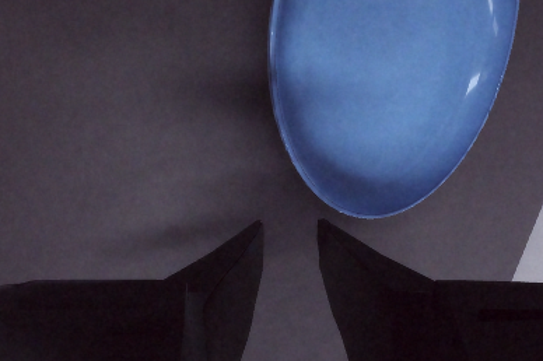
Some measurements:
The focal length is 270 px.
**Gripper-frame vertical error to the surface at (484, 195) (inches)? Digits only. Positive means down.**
2.3

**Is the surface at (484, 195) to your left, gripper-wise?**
No

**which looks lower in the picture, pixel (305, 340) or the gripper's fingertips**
Pixel (305, 340)

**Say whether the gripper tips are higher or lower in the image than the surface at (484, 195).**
Lower

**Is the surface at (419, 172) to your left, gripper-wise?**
No

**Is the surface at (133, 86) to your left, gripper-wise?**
Yes

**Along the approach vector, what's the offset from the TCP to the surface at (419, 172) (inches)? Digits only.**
4.3

